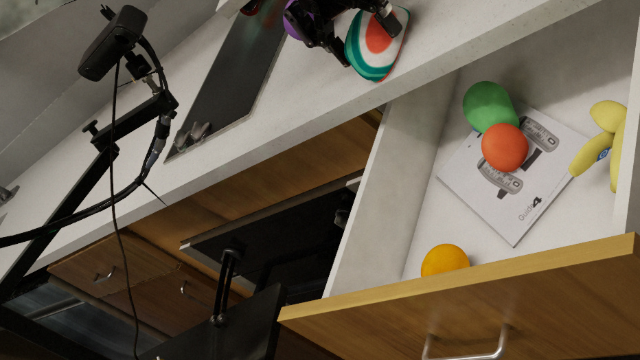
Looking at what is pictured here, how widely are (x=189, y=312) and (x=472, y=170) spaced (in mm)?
1128

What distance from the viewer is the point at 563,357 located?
742 mm

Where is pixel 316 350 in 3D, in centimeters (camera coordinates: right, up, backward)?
(-0.7, -40.6, -187.2)

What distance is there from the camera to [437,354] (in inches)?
32.85

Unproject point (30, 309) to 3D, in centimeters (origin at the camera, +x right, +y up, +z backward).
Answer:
(-83.0, -37.1, -226.5)

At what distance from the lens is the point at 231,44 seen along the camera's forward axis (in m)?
1.592

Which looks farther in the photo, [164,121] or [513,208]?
[164,121]

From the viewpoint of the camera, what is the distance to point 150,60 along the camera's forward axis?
215.7cm

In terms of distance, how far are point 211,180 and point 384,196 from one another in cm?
40.1

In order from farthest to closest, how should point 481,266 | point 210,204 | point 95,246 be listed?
point 95,246 > point 210,204 > point 481,266

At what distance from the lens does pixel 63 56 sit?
2.313 m

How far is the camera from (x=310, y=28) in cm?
101.4

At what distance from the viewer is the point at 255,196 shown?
1352 millimetres

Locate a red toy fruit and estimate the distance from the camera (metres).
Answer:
(503,152), 0.886 metres

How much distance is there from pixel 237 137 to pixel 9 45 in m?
1.398

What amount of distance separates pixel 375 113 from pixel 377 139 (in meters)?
0.062

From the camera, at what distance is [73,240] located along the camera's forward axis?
5.755 ft

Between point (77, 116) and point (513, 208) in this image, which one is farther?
point (77, 116)
